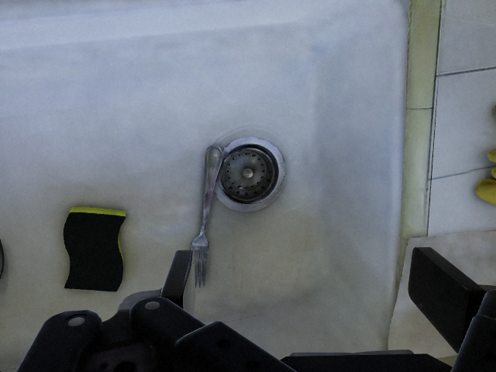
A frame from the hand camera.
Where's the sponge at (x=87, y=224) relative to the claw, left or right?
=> left
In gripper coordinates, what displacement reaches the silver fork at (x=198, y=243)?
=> left: 0.078 meters, down: 0.158 meters and forward: 0.399 meters
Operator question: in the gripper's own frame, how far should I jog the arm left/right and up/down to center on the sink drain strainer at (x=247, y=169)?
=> left: 0.003 meters and down: 0.049 meters
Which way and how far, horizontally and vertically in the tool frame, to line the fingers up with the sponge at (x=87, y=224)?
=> left: 0.216 meters and down: 0.106 meters
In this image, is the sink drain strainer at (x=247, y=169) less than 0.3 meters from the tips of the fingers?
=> nope
